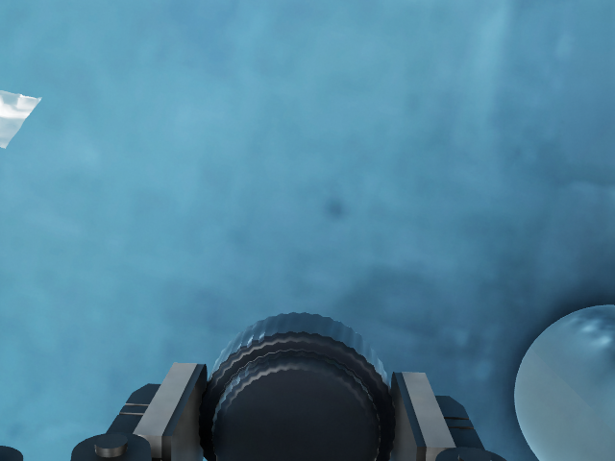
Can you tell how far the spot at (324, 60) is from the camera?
22.5 cm
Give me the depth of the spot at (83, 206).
23.3 cm
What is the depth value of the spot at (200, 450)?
15.0 cm
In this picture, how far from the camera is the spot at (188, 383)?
14.0 cm
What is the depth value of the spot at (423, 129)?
22.8 cm
